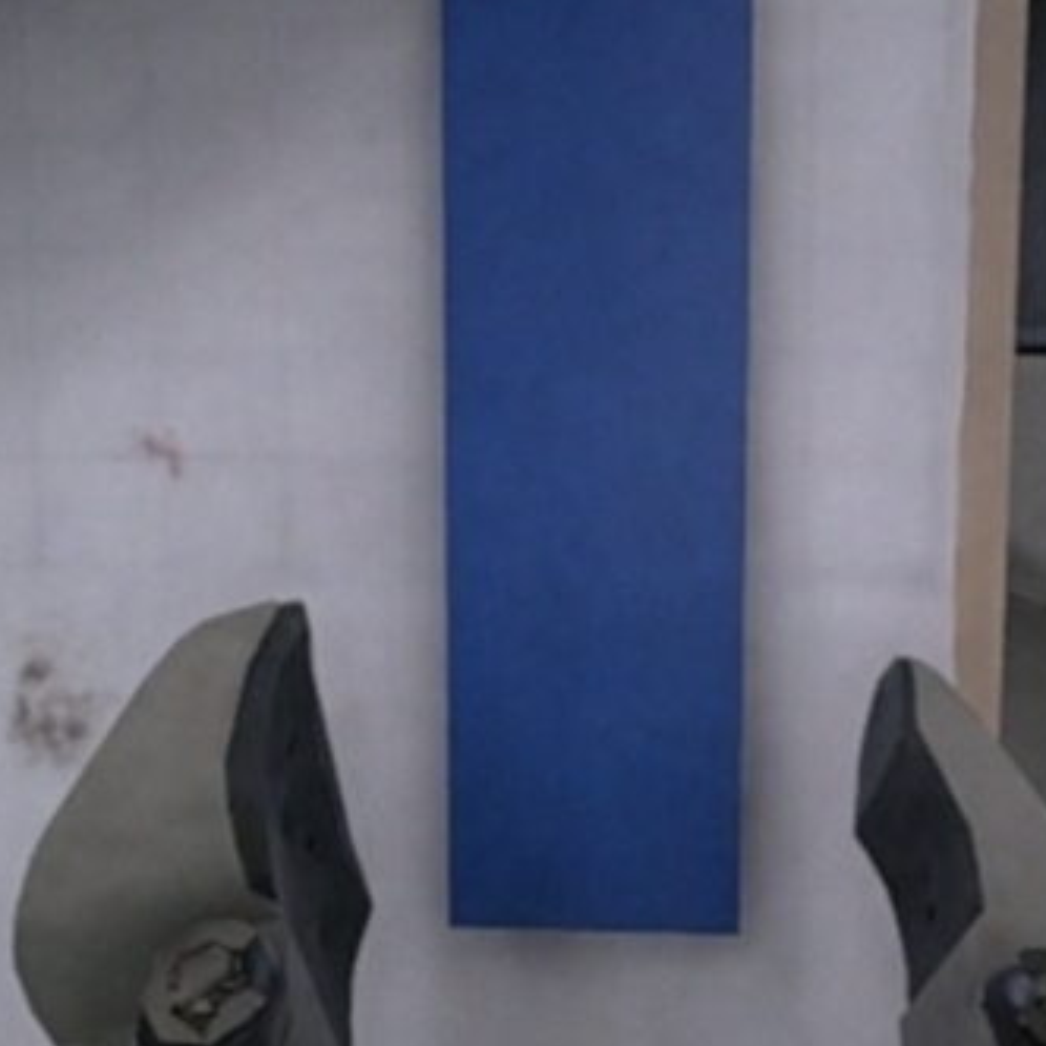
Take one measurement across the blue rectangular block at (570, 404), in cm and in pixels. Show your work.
Real size ~ 4.9 cm
Edges: (445, 404), (746, 404)
Size in pixels = 746 - 445 = 301 px
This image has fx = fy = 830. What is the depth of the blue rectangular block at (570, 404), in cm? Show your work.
Distance from the camera = focal length * real size / size in pixels = 830 * 4.9 / 301 = 13.5 cm
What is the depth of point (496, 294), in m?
0.135
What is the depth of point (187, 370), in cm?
15.3
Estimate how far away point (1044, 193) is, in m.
0.544
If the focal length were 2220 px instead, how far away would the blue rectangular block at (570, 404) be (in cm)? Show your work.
Distance from the camera = focal length * real size / size in pixels = 2220 * 4.9 / 301 = 36.1 cm
